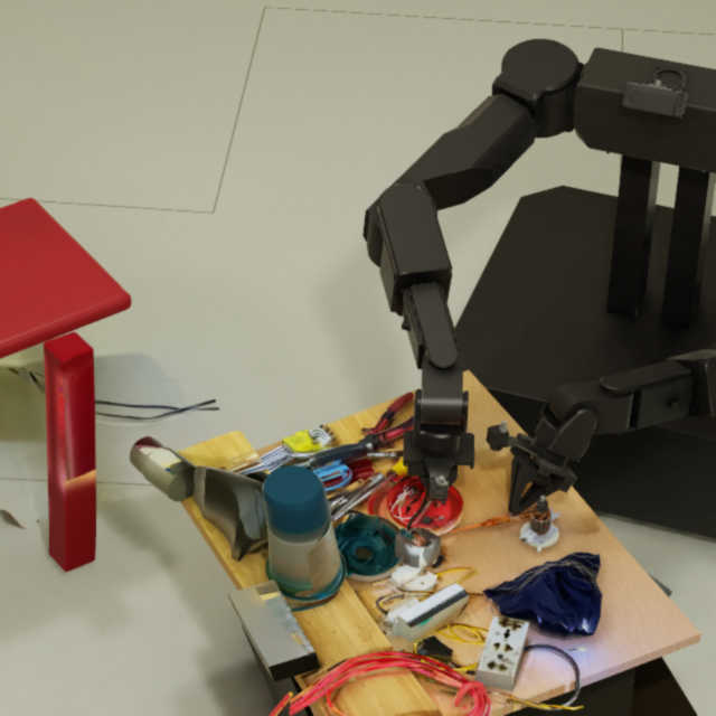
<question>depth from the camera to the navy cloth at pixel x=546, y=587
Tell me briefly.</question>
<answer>3.19 m from the camera.</answer>
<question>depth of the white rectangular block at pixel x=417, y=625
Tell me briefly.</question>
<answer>3.17 m from the camera.</answer>
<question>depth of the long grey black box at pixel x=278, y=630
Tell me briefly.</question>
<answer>3.13 m from the camera.</answer>
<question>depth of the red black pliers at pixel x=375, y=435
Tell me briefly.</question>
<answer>3.52 m from the camera.</answer>
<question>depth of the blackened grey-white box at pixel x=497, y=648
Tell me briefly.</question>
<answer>3.14 m from the camera.</answer>
